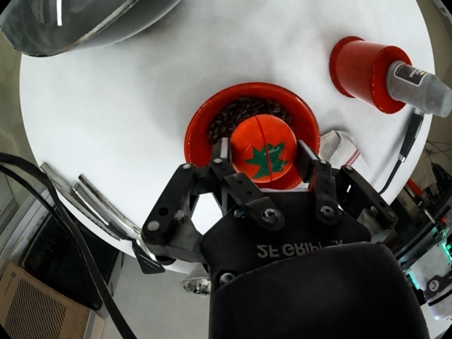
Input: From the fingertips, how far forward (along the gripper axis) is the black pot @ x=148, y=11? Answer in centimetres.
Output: roughly 1.6 cm
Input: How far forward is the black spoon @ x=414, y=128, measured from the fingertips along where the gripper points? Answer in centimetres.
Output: roughly 7.2 cm
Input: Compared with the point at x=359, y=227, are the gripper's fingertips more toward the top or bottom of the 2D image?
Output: top
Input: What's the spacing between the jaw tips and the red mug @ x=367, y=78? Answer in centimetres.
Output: roughly 13.5 cm
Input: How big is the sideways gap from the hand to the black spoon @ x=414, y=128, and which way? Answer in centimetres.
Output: right: 31.2 cm
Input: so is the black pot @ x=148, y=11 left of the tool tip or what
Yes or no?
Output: yes
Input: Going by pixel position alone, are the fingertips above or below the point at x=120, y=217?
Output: above
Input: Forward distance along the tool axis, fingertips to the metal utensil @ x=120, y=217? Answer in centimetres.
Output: roughly 9.5 cm
